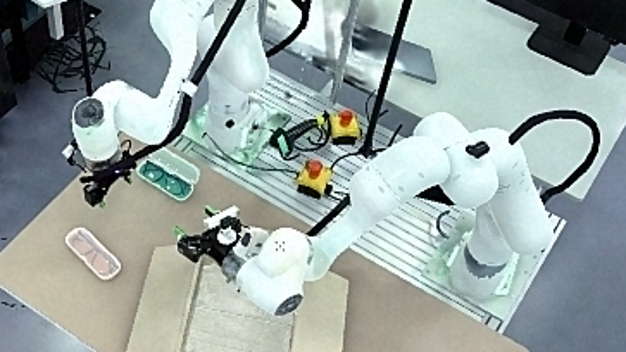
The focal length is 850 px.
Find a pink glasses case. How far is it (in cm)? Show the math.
Location: (104, 270)
Opposite edges: (70, 231), (115, 276)
Size in the image = √((115 - 70)² + (276 - 231)²) = 64 px
Real size ≈ 16.5 cm
Depth = focal length × real size / size in the image = 850 × 16.5 / 64 = 219.1 cm
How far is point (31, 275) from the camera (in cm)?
207.7
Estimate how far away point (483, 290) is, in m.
2.204
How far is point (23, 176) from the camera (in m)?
3.366
